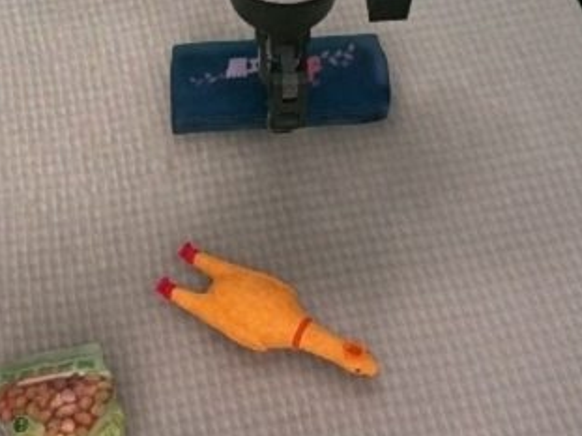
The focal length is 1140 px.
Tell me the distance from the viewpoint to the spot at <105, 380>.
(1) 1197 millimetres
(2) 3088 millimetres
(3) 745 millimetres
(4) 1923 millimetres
3
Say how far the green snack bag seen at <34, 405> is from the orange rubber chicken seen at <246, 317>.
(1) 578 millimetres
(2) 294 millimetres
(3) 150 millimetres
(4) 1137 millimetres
3
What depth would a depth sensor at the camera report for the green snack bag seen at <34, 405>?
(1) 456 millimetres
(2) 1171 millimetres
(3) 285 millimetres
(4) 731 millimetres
4
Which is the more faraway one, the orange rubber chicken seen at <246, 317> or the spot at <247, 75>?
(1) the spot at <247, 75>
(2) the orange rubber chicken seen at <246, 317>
1
